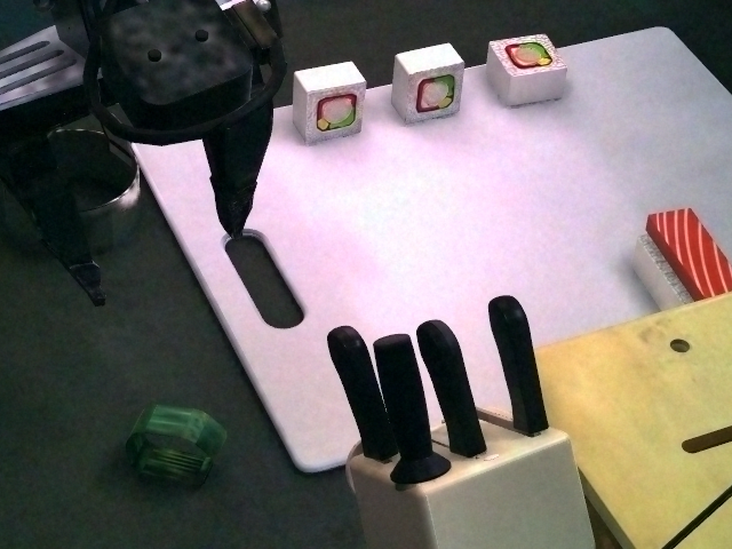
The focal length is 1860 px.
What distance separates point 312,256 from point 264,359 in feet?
0.275

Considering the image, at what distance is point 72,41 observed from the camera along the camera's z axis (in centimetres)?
76.4

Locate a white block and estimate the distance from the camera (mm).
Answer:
(439, 84), 1085 mm

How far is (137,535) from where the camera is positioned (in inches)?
33.87

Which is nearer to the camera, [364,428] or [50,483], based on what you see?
[364,428]

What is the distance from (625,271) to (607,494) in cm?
27.8

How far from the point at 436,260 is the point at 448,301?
0.033m

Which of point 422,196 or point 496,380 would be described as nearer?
point 496,380

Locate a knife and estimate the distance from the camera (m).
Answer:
[510, 347], 0.736 m

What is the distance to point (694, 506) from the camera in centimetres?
74.9

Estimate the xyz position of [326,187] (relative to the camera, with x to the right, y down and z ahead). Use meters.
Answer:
(-0.022, -0.049, 1.050)

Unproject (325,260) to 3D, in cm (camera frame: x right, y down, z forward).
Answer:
(-2.2, -0.8, 100.3)

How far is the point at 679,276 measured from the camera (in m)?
0.970

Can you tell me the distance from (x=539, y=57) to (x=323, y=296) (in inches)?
9.13

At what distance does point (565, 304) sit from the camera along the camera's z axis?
0.987 m

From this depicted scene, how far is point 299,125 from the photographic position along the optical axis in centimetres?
107.9

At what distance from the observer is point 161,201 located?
1033mm

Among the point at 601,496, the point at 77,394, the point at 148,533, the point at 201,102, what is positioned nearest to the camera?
the point at 201,102

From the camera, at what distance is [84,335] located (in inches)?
37.69

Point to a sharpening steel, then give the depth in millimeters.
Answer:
[419,468], 717 millimeters
